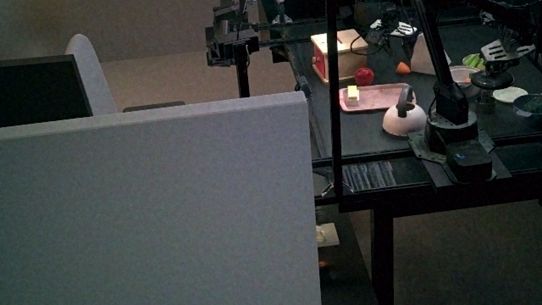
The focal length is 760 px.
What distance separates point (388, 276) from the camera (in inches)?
79.12

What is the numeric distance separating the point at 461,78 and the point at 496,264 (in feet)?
2.620

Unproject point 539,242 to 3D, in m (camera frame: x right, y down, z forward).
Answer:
(1.004, 0.337, 2.854)

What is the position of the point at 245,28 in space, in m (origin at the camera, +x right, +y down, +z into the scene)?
(-0.081, -0.389, 2.399)

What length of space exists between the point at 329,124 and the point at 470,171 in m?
0.522

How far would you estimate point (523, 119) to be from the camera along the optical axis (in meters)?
2.067

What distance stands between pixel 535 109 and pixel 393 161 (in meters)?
0.426

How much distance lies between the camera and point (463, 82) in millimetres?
2230

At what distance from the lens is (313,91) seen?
2388 mm

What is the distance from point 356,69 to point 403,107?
0.414 m

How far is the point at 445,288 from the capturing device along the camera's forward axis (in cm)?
268.1

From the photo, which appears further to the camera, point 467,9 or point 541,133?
point 467,9

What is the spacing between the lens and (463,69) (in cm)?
232.5

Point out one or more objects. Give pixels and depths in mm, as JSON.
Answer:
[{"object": "white toy kettle", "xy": [406, 113], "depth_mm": 2062}, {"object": "pot lid", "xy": [494, 80], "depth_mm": 2076}]

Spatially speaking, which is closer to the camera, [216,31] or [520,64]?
[520,64]

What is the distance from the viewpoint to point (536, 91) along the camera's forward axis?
2267mm

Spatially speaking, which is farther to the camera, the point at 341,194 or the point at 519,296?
the point at 519,296

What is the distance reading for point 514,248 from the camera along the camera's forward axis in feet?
9.307
